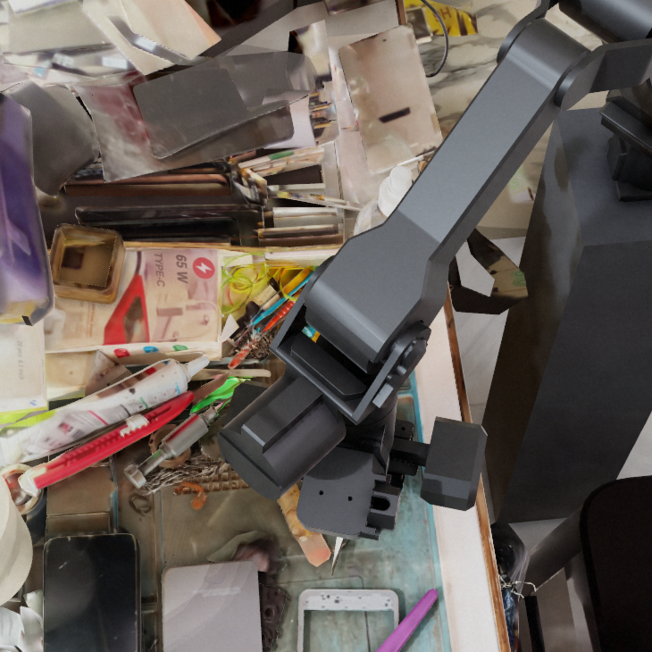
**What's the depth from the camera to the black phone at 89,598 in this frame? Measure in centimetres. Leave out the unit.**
99.9

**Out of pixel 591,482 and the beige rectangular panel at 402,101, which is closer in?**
beige rectangular panel at 402,101

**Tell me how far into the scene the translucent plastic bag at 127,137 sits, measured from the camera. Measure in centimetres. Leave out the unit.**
109.8

